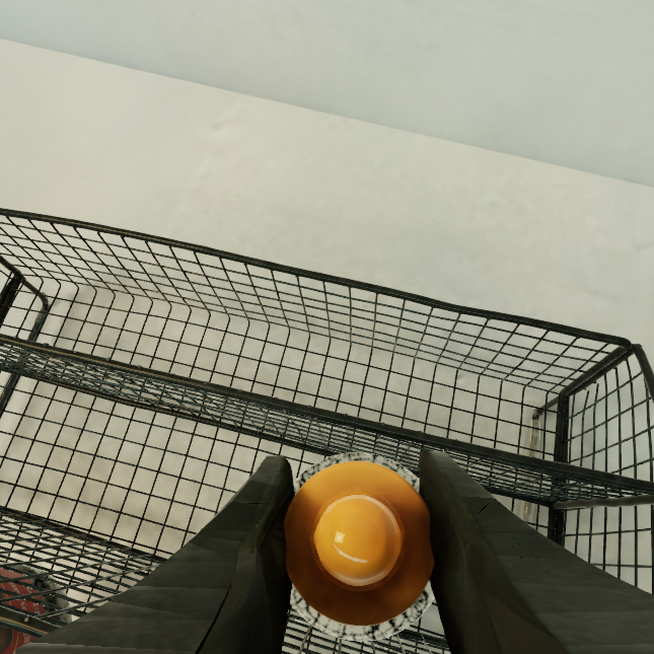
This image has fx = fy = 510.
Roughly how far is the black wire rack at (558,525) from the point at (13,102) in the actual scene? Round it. 0.53 m
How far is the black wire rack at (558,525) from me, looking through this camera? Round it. 0.26 m
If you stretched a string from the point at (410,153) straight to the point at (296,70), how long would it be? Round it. 0.11 m
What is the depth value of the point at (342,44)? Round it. 0.38 m
